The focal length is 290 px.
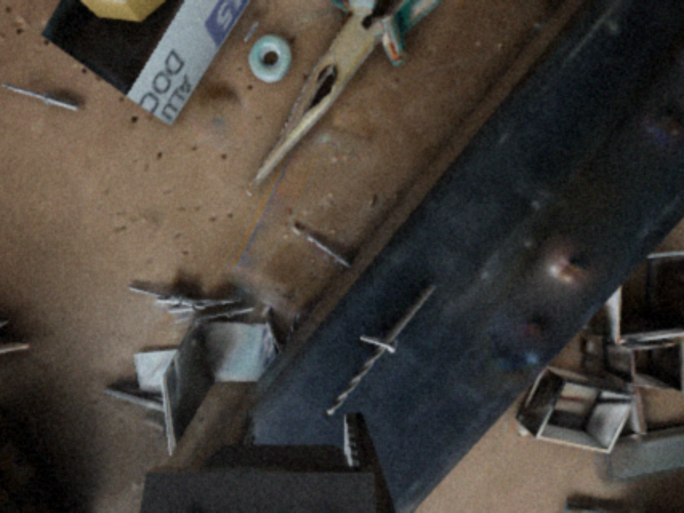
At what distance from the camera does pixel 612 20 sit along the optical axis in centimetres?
14.3

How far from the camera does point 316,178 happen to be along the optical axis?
0.598 feet

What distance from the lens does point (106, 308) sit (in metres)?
0.179

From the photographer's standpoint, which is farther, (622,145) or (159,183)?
(159,183)

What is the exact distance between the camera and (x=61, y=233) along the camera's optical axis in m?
0.171

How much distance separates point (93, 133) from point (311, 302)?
6.82 inches

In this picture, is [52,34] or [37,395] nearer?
[52,34]

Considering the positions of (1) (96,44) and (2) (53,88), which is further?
(2) (53,88)

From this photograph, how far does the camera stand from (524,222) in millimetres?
150

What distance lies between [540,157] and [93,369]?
0.966 feet

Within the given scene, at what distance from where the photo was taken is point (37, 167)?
16.5cm

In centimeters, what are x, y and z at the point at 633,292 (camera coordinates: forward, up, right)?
(21.0, -2.4, 19.2)

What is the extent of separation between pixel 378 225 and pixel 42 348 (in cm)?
24.1

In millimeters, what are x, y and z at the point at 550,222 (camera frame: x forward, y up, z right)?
(151, 17, 101)

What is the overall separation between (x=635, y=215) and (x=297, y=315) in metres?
0.186

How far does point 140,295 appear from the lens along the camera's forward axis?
0.590 feet

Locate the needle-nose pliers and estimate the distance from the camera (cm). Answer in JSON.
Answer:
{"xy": [359, 31], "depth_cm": 16.3}

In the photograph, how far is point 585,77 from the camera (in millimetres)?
145

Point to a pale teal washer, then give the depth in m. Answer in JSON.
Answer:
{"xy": [281, 68], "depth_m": 0.169}

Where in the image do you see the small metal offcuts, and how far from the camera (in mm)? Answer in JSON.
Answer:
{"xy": [186, 385], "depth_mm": 162}
